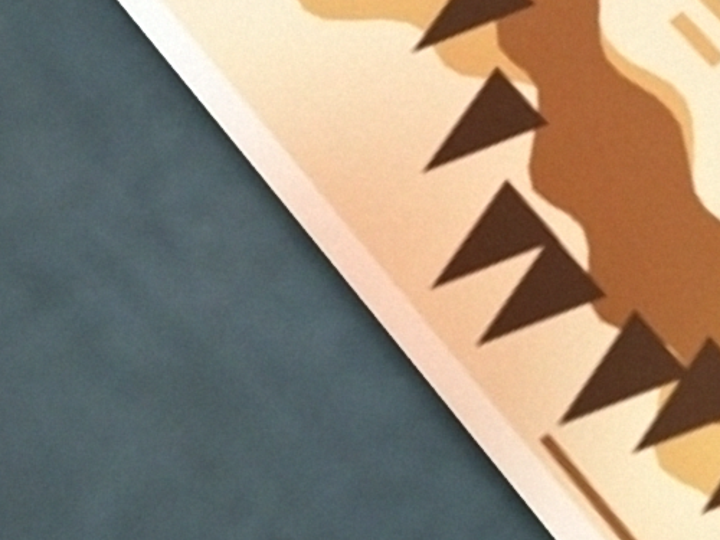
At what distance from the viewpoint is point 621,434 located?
480mm

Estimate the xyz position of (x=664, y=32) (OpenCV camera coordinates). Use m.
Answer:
(0.031, -0.024, 0.494)

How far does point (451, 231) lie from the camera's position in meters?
0.489

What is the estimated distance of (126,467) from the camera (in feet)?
1.597

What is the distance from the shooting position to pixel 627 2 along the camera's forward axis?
1.627 feet

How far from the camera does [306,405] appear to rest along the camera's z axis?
0.488 meters

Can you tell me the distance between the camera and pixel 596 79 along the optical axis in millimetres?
493

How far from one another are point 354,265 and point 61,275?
3.1 centimetres

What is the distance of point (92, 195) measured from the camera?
49.8 centimetres

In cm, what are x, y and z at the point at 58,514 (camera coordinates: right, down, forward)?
(-3.0, 2.5, 48.6)

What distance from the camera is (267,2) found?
501 mm

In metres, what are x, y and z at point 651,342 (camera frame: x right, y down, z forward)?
(0.029, 0.007, 0.483)

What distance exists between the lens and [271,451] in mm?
486
